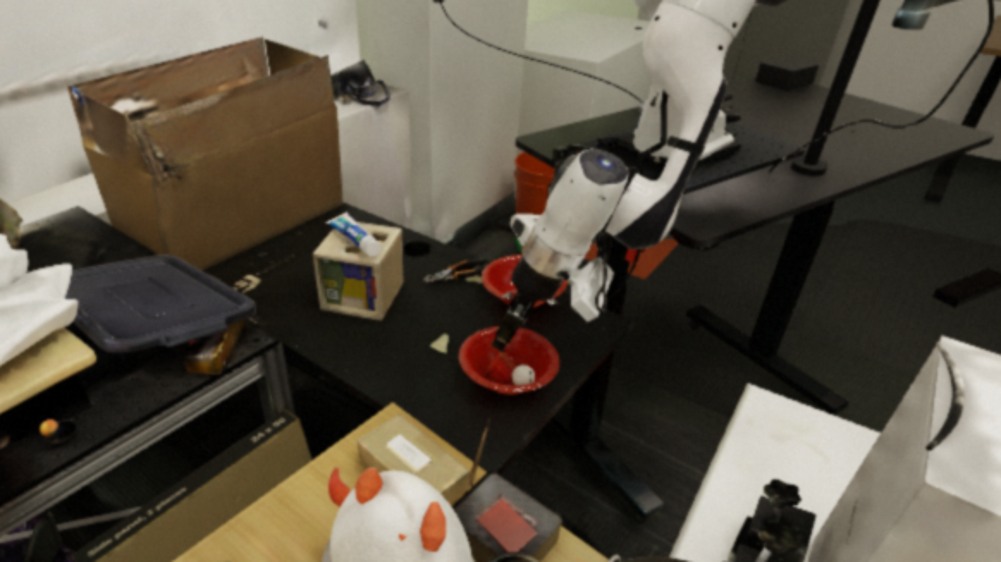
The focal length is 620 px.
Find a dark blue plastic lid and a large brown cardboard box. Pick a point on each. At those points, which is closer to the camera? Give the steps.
Dark blue plastic lid: pixel (128, 317), depth: about 103.1 cm
Large brown cardboard box: pixel (251, 134), depth: about 137.6 cm
Comparison: 103.1 < 137.6
Closer: dark blue plastic lid
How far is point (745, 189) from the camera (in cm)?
129.4
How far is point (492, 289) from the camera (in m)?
1.267
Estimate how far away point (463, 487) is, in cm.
88.9
